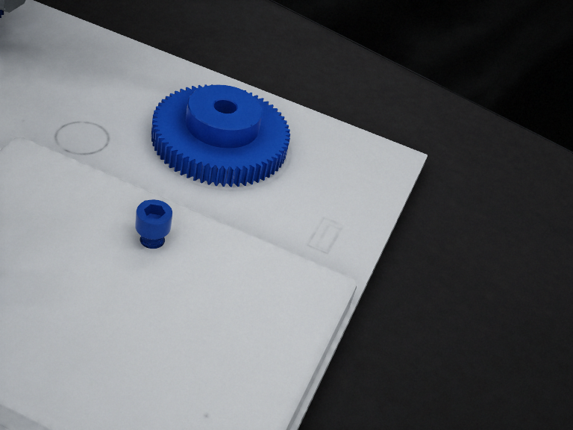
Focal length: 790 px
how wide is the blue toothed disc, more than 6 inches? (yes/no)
no
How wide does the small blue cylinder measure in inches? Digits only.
0.5
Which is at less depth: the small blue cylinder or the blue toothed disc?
small blue cylinder
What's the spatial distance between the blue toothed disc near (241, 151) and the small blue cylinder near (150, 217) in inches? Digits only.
2.9
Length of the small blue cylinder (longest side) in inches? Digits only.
0.7
